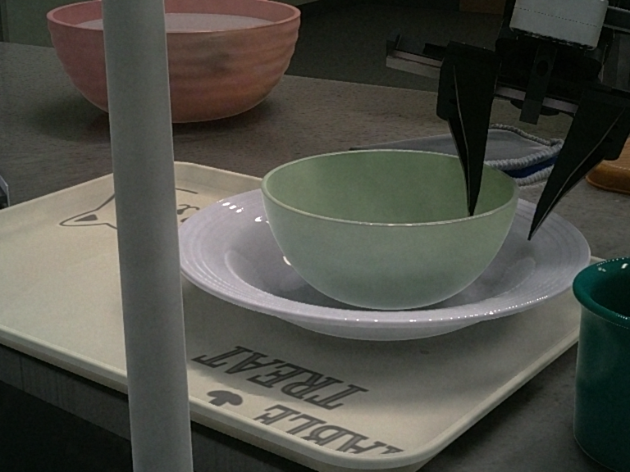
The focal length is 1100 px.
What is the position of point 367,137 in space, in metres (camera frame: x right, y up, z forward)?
(0.046, 0.086, 0.949)

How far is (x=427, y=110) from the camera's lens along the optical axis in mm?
1045

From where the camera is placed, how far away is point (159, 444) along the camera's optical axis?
15.77 inches

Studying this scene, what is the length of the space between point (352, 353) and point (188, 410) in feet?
0.459

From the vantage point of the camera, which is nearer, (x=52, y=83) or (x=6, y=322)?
(x=6, y=322)

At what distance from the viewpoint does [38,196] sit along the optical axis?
2.590 feet

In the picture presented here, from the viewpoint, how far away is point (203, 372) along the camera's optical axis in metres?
0.521

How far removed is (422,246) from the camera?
0.525 metres

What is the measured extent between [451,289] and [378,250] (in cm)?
5.4

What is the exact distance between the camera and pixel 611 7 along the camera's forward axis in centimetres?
51.2

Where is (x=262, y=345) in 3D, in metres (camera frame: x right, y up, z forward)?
(-0.026, -0.055, 0.549)

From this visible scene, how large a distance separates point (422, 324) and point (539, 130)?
1.718 ft

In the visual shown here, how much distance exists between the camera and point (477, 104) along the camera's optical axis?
57.2 centimetres

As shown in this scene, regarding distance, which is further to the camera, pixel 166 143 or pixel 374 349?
pixel 374 349

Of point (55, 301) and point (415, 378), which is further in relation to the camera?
point (55, 301)

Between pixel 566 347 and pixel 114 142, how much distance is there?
0.868ft

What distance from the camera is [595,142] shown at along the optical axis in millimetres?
564
